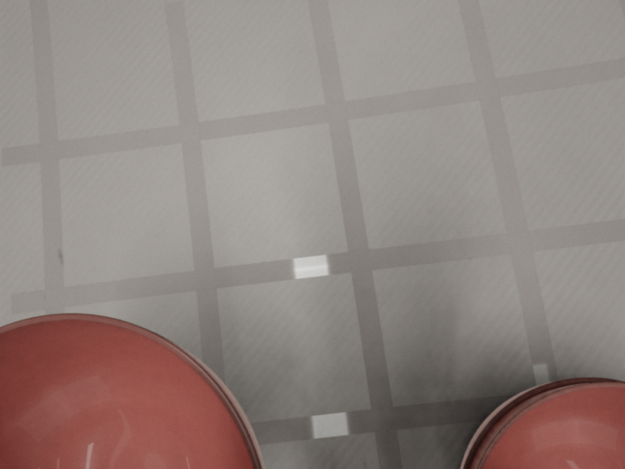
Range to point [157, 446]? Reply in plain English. Close to 7.6 in.
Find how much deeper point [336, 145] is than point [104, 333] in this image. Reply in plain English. 5.5 in more distance.
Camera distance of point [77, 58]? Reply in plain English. 13.0 in.
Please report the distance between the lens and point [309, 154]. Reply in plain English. Somewhere near 12.1 in.
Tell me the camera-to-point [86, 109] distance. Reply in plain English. Somewhere near 12.7 in.
